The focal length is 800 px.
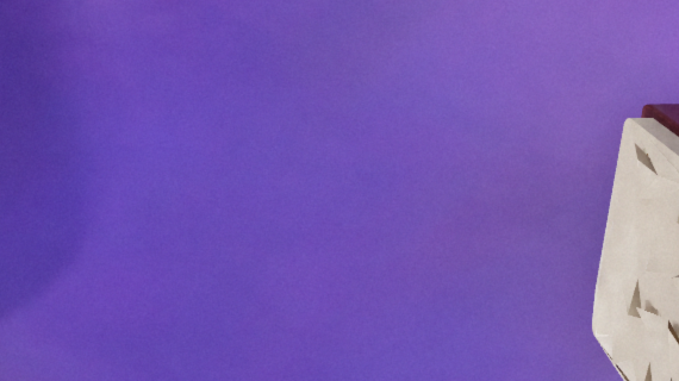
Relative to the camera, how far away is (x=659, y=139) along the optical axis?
0.216ft

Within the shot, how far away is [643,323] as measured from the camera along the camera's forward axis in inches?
2.74

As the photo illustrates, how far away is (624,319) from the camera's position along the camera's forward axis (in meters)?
0.072

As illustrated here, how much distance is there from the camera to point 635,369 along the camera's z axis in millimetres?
70

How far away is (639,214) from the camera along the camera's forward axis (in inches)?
2.71

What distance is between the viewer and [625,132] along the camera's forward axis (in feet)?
0.234
